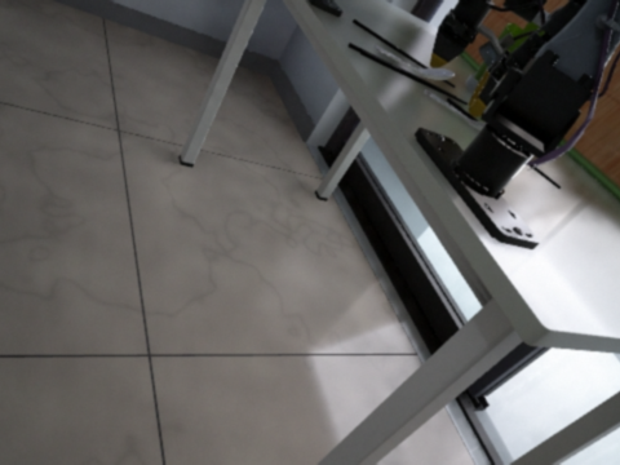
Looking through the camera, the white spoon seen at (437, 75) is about 92.0 centimeters away.
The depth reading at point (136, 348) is 102.5 centimeters.
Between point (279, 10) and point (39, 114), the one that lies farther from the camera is point (279, 10).
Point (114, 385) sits 94.4 centimeters from the camera.
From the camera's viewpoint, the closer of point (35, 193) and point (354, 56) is point (354, 56).
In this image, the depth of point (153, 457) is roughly 88.6 centimeters.
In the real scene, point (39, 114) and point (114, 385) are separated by 86.5 centimeters, point to point.
